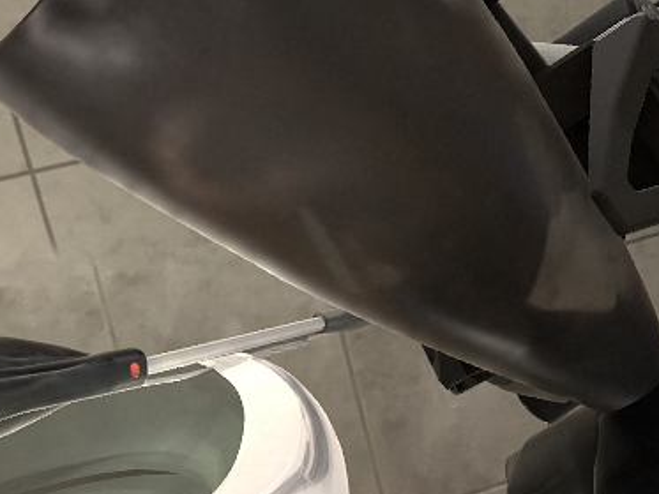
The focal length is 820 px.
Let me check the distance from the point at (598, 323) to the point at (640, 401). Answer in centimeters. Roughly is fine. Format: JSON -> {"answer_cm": 4}
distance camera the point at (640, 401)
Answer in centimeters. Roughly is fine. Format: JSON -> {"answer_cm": 25}
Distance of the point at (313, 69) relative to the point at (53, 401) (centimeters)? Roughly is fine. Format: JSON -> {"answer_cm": 59}
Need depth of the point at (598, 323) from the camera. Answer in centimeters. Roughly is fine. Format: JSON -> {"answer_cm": 23}
